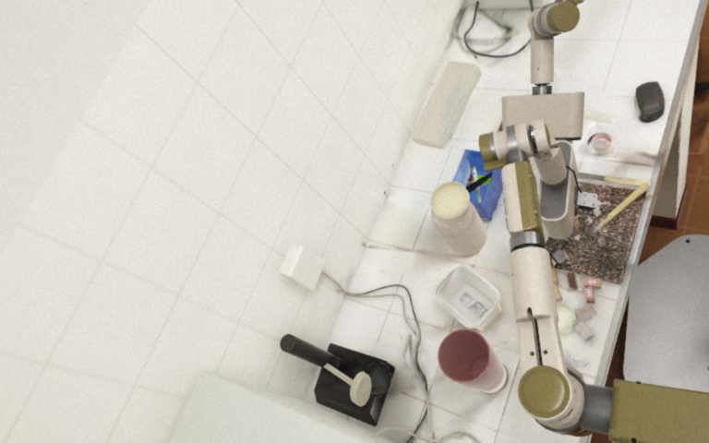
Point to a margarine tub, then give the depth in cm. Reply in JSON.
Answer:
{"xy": [451, 293], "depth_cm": 124.4}

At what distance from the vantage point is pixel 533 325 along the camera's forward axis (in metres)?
0.713

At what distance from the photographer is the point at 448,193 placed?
120.2 centimetres

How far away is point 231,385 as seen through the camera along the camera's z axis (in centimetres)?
95.1

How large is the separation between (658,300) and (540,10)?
1.000m

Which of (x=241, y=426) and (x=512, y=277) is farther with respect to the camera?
(x=241, y=426)

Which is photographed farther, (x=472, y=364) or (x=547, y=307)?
(x=472, y=364)

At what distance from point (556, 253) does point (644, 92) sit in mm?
411

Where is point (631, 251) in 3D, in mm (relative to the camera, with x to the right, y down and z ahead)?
(558, 60, 1133)

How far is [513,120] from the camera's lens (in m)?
1.105

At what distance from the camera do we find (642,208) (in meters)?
1.148

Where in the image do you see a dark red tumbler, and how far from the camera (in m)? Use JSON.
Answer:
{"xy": [472, 366], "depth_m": 1.151}

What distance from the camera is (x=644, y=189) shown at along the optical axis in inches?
45.52

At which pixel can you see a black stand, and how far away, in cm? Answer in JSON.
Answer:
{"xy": [349, 378], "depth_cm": 121.0}

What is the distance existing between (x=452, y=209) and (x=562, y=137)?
0.258 meters

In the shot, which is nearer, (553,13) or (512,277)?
(512,277)

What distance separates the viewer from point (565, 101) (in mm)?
1047

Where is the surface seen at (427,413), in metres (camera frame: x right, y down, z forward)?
(0.152, 0.399, 1.169)

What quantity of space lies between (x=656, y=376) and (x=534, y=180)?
102.6 cm

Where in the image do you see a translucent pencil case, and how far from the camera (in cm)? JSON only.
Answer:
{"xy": [431, 125], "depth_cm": 143.1}

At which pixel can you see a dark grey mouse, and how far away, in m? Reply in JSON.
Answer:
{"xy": [645, 95], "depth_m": 1.224}

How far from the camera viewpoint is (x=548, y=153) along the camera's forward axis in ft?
2.767

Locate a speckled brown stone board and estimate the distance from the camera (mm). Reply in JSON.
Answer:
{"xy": [612, 267], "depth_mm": 1125}
